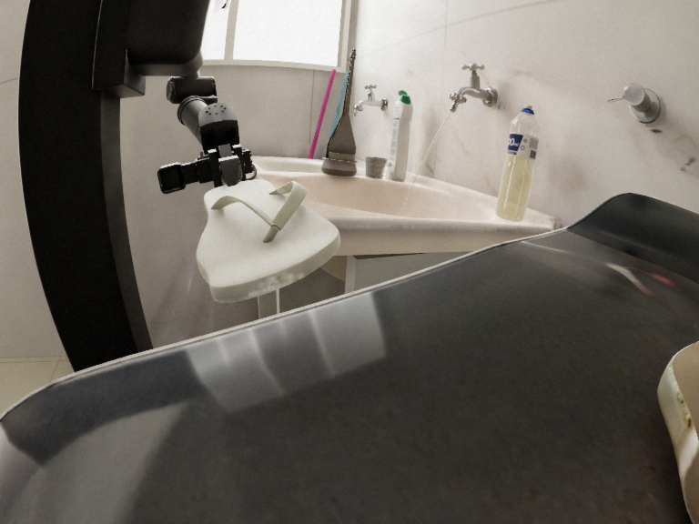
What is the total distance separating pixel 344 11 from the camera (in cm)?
114.8

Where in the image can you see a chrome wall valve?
(643,105)

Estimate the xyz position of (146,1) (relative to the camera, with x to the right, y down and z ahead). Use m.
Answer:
(-0.322, -0.414, 0.330)

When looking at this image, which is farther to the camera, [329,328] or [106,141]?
[106,141]

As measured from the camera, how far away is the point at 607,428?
0.073 m

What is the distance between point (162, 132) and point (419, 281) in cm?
129.5

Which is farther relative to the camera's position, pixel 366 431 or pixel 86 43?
pixel 86 43

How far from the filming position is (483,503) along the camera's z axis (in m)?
0.064

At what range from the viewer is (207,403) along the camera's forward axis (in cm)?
10.2

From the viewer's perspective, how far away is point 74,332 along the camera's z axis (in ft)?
1.594

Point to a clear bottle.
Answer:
(523, 146)

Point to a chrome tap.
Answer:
[491, 100]

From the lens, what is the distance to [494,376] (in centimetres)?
10.6

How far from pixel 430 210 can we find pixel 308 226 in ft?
2.113

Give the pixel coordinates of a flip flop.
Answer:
(242, 218)

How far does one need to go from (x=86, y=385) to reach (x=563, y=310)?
226mm

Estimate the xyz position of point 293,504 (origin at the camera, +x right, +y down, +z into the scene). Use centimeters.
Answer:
(-1.5, 6.4, 6.9)

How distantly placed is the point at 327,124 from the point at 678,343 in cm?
141.1

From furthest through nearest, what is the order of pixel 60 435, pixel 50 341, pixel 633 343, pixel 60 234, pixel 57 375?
pixel 50 341, pixel 57 375, pixel 60 234, pixel 633 343, pixel 60 435

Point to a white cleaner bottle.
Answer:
(399, 146)

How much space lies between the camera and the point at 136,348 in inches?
22.20

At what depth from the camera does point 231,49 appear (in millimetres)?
1049
